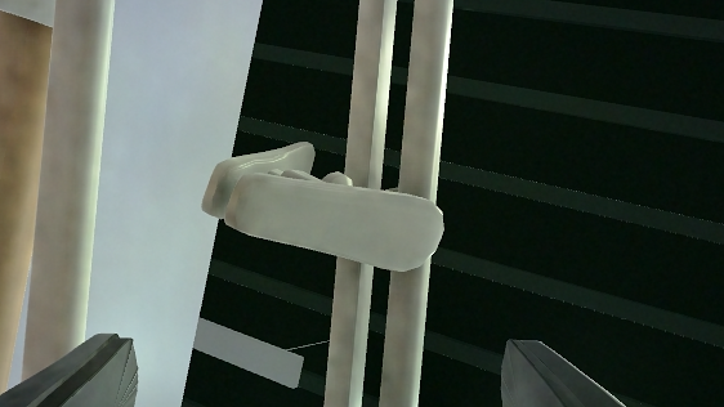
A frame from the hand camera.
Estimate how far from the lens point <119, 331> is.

Close to 71 centimeters.

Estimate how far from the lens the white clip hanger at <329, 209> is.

Close to 15 centimeters.

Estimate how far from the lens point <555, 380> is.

Close to 12 centimeters.

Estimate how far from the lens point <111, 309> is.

Close to 69 centimeters.

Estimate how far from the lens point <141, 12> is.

Close to 65 centimeters.

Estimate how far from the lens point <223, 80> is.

Close to 76 centimeters.

